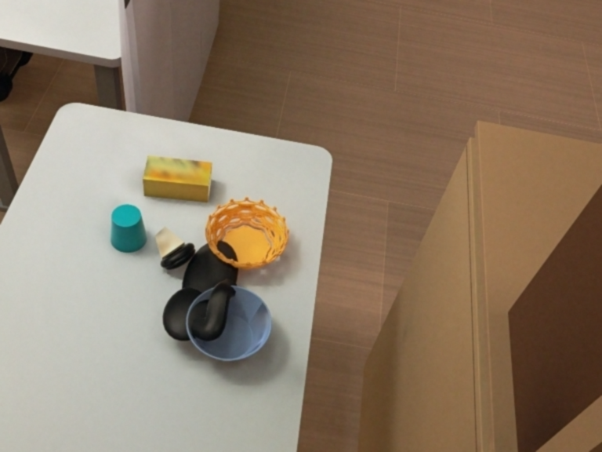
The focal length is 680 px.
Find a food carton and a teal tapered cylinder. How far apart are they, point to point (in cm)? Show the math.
Food carton: at (187, 173), depth ≈ 132.9 cm
Teal tapered cylinder: at (123, 220), depth ≈ 121.8 cm
Gap across the image ≈ 13.4 cm
Depth gap = 132.9 - 121.8 = 11.1 cm
Total distance = √(gap across the image² + depth gap²) = √(13.4² + 11.1²) = 17.4 cm
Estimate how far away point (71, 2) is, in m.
1.684
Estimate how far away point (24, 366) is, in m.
1.102
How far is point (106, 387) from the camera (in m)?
1.100
